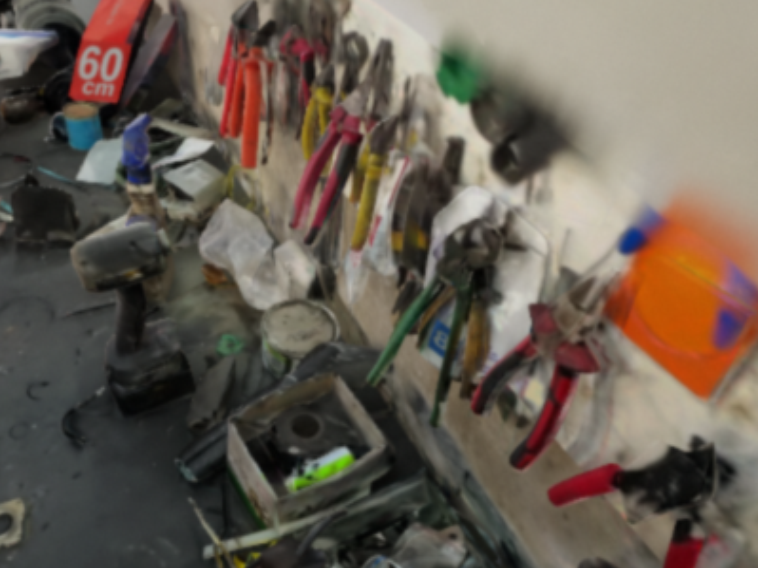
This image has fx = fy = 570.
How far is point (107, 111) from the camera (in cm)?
121.5
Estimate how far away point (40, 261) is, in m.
0.922
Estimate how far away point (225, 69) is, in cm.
81.7
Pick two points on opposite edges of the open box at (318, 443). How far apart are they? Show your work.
Real size ~ 17.4 cm
Edge pixels: (235, 492), (368, 414)
Apparent size = sqrt((368 - 235)**2 + (492 - 414)**2) = 154 px
